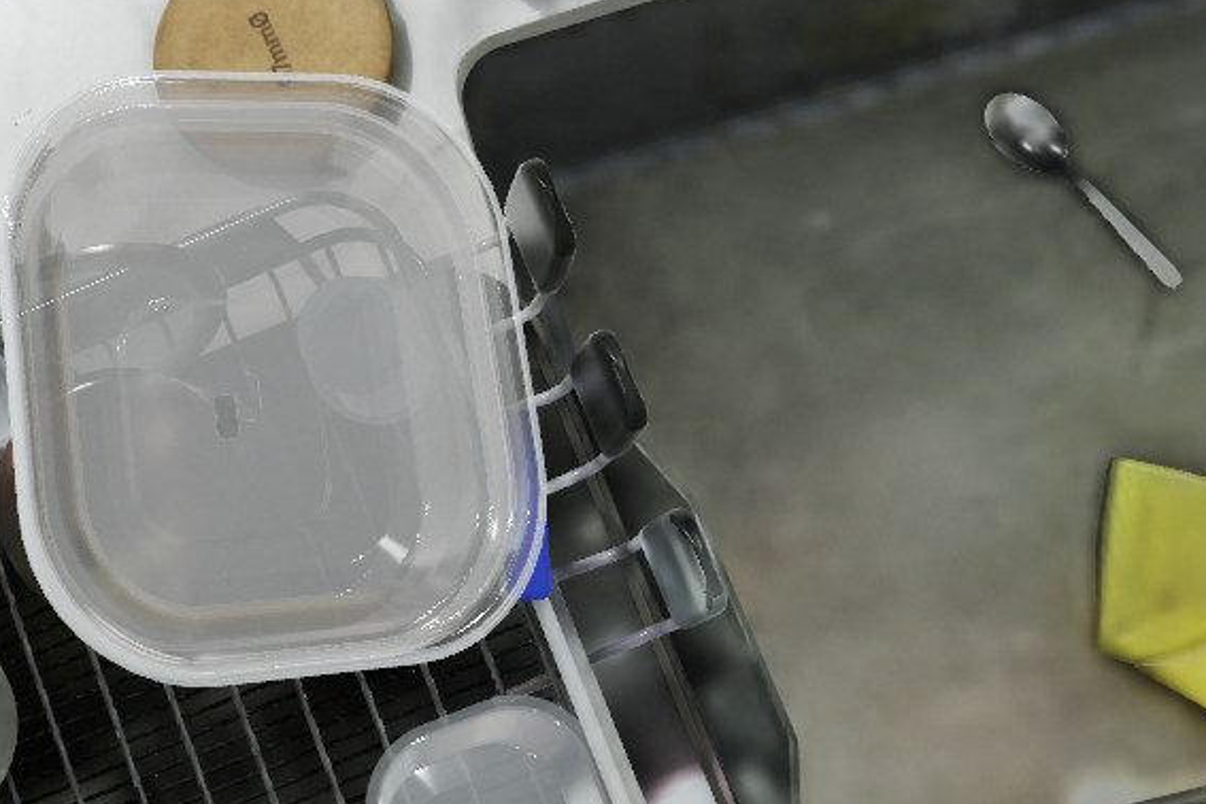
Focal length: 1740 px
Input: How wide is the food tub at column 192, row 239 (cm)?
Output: 14.9
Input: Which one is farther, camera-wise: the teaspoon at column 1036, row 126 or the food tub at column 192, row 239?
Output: teaspoon
